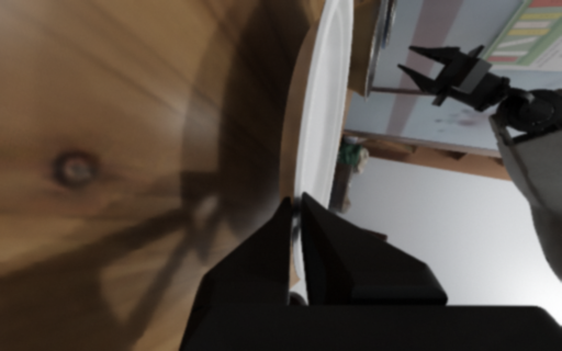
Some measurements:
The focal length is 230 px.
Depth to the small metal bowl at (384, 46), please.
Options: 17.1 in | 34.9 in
17.1 in

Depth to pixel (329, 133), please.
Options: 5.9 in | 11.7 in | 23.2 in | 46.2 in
11.7 in

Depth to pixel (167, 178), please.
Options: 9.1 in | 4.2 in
4.2 in

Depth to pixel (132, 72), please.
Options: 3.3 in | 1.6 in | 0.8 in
3.3 in

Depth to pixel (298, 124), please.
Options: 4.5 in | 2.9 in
4.5 in

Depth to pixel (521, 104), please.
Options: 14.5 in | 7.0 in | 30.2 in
14.5 in

